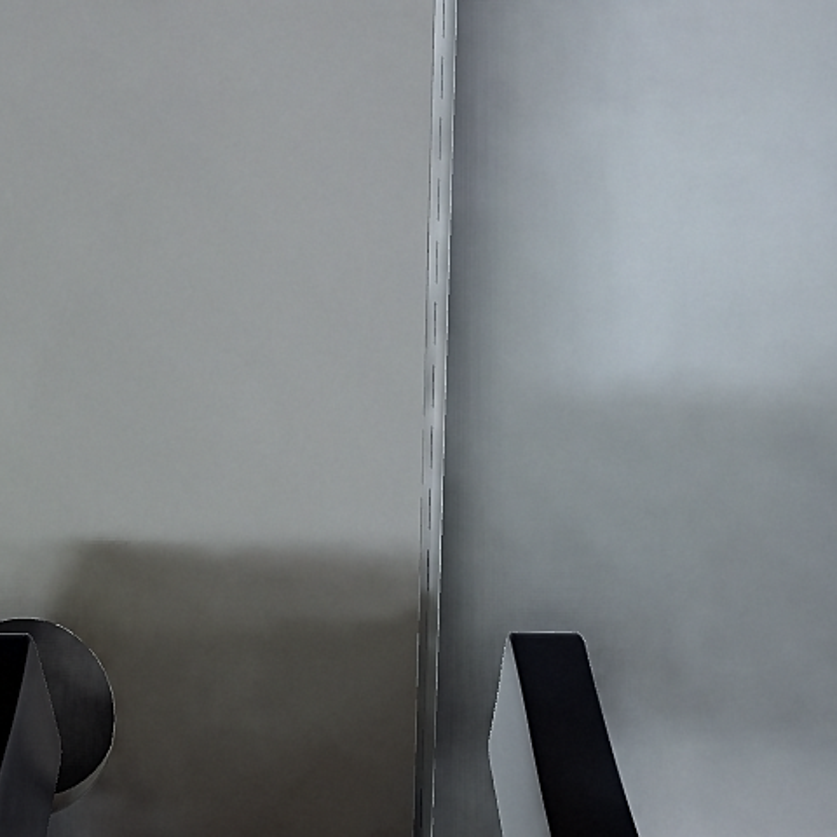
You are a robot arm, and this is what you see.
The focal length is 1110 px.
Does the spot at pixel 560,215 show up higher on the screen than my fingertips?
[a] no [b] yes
[b]
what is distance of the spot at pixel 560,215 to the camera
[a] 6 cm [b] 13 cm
[b]
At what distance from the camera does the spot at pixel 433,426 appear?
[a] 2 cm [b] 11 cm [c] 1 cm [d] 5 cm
[b]
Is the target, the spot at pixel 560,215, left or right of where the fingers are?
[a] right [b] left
[a]
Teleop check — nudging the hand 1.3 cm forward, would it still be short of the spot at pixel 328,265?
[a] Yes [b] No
[a]
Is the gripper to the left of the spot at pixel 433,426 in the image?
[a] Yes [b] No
[a]
